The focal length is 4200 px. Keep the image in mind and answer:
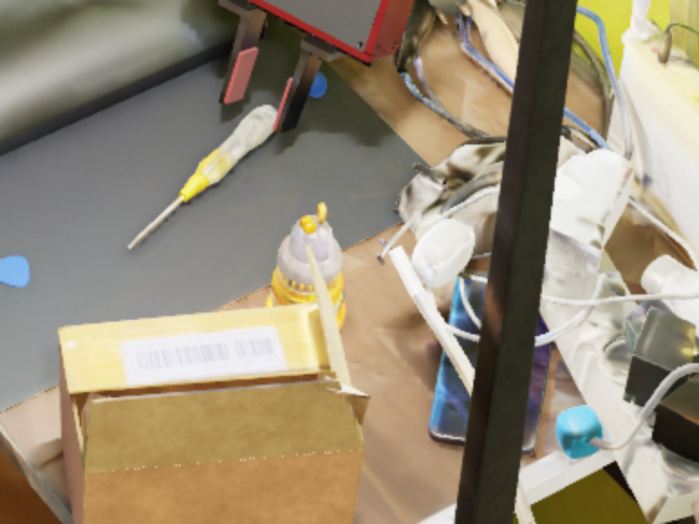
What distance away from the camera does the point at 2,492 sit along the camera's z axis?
3.745 m

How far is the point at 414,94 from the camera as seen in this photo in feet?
10.177

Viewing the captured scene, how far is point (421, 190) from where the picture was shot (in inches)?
118.60

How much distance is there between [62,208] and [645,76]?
1.397ft

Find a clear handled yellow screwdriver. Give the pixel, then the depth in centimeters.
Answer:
(257, 131), 304.2 centimeters

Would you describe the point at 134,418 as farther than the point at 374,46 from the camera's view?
No

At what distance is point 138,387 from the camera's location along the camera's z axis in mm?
2731

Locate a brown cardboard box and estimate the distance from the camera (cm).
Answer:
(212, 481), 271.6 cm

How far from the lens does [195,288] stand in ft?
9.686

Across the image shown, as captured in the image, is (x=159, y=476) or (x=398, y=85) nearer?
(x=159, y=476)

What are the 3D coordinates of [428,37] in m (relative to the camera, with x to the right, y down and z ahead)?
(0.060, -0.169, 3.154)

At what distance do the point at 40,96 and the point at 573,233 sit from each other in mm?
420

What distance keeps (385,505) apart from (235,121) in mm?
377

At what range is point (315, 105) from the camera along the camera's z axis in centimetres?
308.9

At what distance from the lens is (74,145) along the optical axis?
304.4 cm

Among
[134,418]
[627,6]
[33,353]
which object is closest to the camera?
[134,418]

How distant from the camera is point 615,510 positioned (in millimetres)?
3409

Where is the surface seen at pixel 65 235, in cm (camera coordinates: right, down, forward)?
(-20.2, -1.9, 298.0)

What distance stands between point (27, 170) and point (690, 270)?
1.588ft
